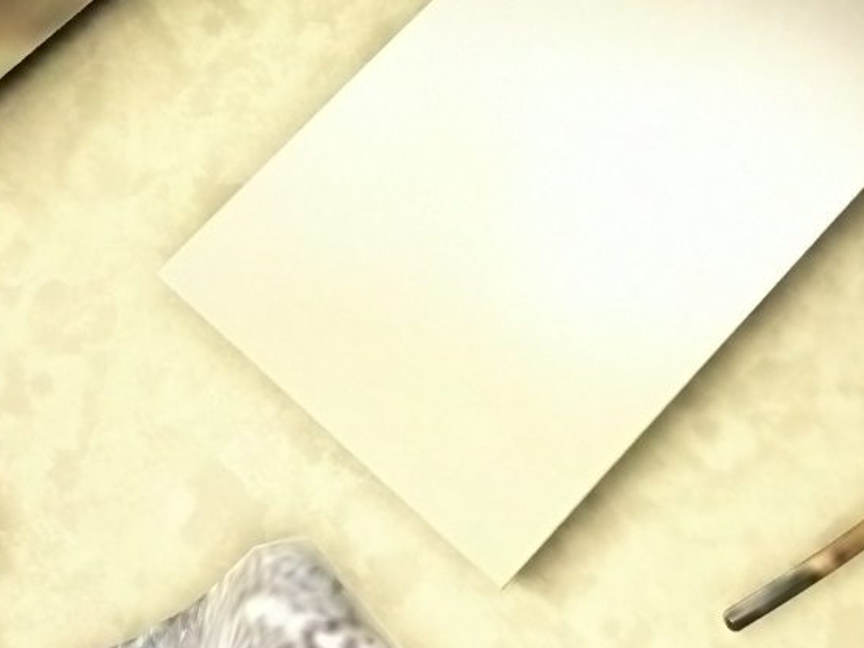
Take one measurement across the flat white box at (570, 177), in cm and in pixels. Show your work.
Actual size ≈ 8.5 cm
Edge pixels: (413, 20), (730, 337)
Apparent size = √((730 − 413)² + (337 − 20)²) = 448 px
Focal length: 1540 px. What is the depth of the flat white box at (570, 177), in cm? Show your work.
Distance = focal length × actual size / apparent size = 1540 × 8.5 / 448 = 29.2 cm
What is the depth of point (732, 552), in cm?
30.8
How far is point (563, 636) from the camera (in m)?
0.306
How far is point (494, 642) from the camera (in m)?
0.306
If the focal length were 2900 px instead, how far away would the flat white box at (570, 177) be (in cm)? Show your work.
Distance = focal length × actual size / apparent size = 2900 × 8.5 / 448 = 55.0 cm
